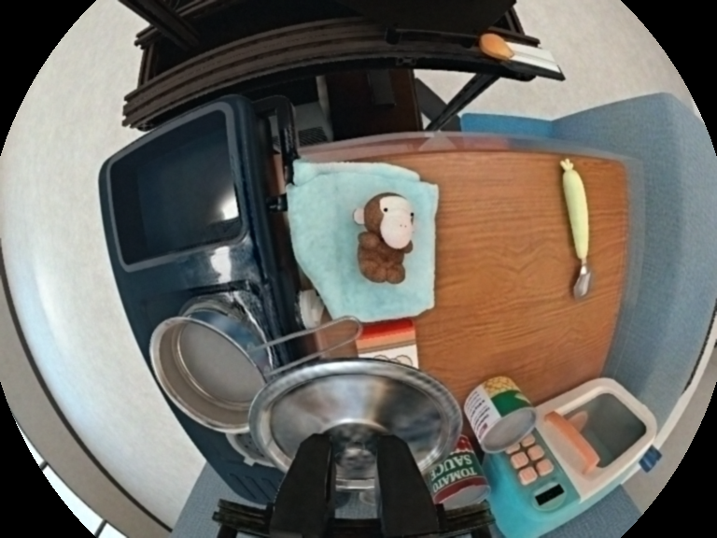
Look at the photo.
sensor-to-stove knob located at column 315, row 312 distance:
18.0 cm.
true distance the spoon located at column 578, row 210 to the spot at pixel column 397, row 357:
21.5 cm.
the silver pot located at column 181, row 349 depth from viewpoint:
16.5 cm.
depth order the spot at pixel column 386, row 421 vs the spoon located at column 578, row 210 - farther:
The spoon located at column 578, row 210.
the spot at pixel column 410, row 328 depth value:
19.7 cm.
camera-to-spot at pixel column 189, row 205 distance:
18.2 cm.
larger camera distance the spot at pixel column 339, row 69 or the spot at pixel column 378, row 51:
The spot at pixel column 339, row 69.
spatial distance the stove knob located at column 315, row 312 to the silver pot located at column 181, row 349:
11.6 cm.
